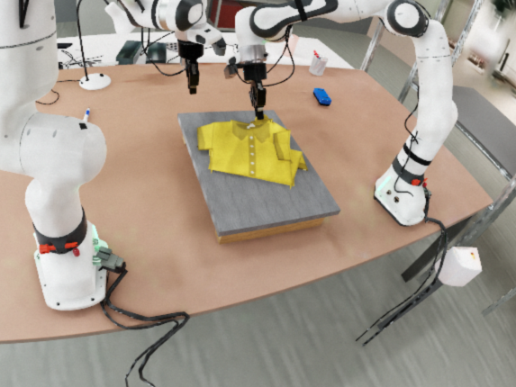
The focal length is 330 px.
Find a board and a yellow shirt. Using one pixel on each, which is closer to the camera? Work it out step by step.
Board: pixel (250, 211), depth ~ 82.3 cm
Yellow shirt: pixel (258, 160), depth ~ 95.2 cm
Compare the depths: 82.3 < 95.2
Closer to the camera: board
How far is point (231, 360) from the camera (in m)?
1.27
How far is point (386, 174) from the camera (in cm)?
104.0
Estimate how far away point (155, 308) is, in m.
0.69
